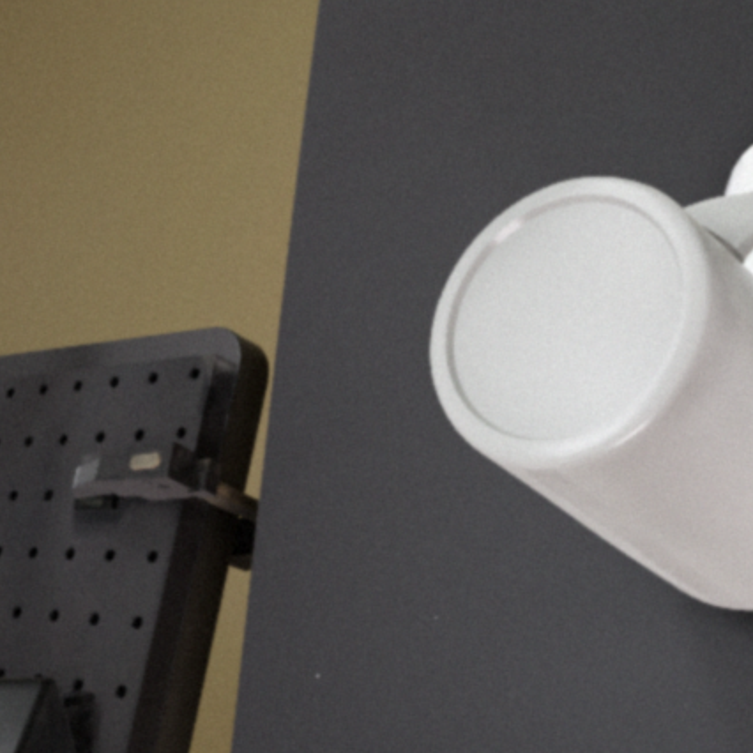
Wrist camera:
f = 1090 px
the white mug left/right of gripper	Right.
the white mug approach depth from the fingertips	9.2 cm.
